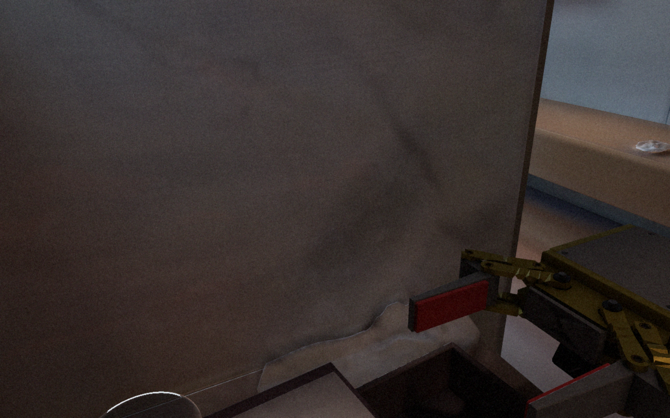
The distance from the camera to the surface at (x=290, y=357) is 552 millimetres.
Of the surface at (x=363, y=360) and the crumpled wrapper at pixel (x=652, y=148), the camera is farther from the crumpled wrapper at pixel (x=652, y=148).
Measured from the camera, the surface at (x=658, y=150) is 1761 millimetres away.
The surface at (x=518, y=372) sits 542 millimetres from the camera.
